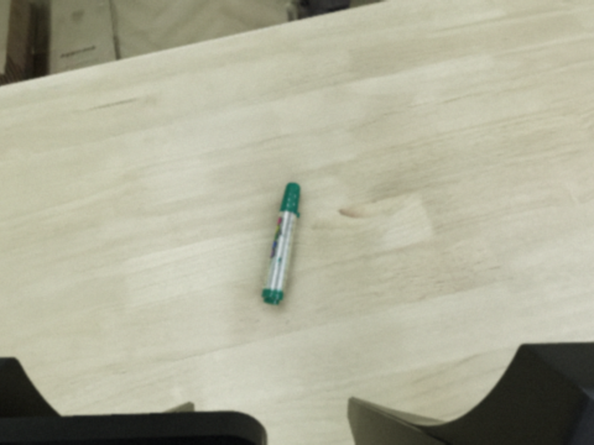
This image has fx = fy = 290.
- Which one is more in the foreground, the point at (66, 12) or the point at (121, 323)?
- The point at (121, 323)
- distance from camera to the marker at (280, 247)? I need it in inches.
- 10.4 inches
- How far from the camera would you say the point at (380, 22) is? I need it in inches.
- 15.2 inches
- I'd like to know the distance between the marker at (280, 247) and the point at (97, 158). I need it in inches.
- 9.3 inches
- For the point at (397, 443) and the point at (313, 99), which is farther from the camera?
- The point at (313, 99)
- hey which is further back, the point at (287, 420) or the point at (97, 158)
- The point at (97, 158)
- What is the true 3D distance from the point at (380, 22) to the point at (313, 99)? I need it in inches.
- 5.9 inches
